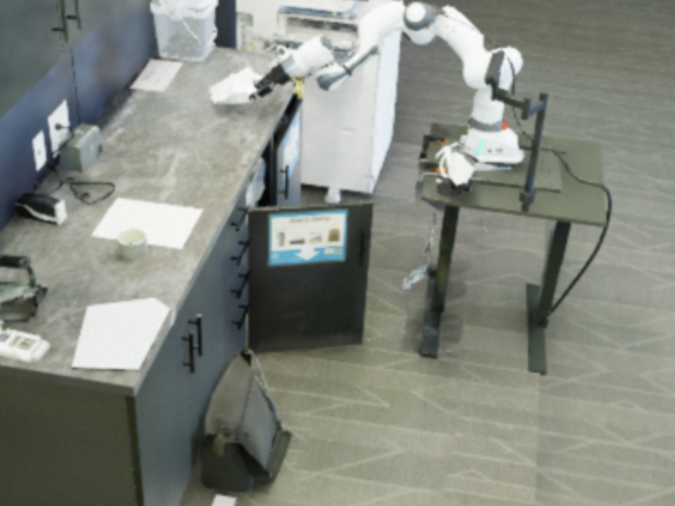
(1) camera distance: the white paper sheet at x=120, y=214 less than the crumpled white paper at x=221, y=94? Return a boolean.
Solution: True
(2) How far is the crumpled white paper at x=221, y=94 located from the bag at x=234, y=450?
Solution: The distance separating the crumpled white paper at x=221, y=94 and the bag at x=234, y=450 is roughly 4.3 feet.
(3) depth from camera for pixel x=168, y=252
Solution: In camera coordinates, pixel x=168, y=252 has a depth of 9.9 feet.
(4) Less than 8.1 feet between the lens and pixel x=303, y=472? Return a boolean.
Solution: False
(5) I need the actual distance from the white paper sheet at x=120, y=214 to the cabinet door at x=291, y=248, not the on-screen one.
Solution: The segment joining the white paper sheet at x=120, y=214 and the cabinet door at x=291, y=248 has a length of 2.4 feet.
